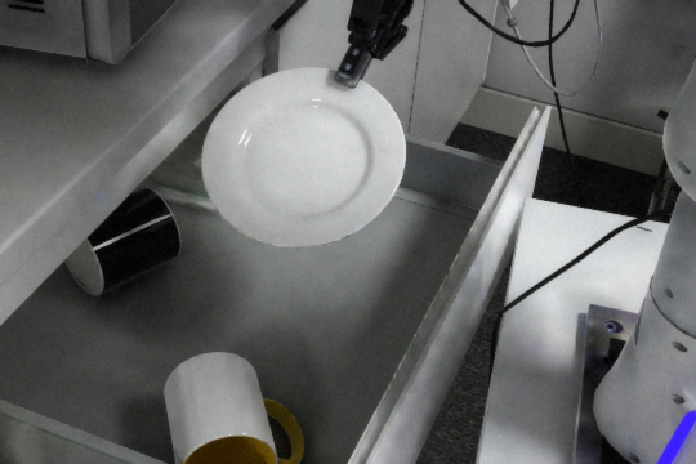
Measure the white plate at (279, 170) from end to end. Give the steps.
True size ≈ 18.8 cm
Endpoints: (201, 157), (405, 157)
Size in the image = 405 − 201 = 204 px
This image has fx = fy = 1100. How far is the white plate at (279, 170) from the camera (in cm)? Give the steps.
Depth = focal length × true size / size in the image = 1100 × 18.8 / 204 = 101.4 cm
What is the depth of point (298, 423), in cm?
99.0
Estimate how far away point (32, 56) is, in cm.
107.5
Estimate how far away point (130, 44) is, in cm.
107.1
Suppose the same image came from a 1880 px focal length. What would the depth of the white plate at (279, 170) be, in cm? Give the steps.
Depth = focal length × true size / size in the image = 1880 × 18.8 / 204 = 173.3 cm
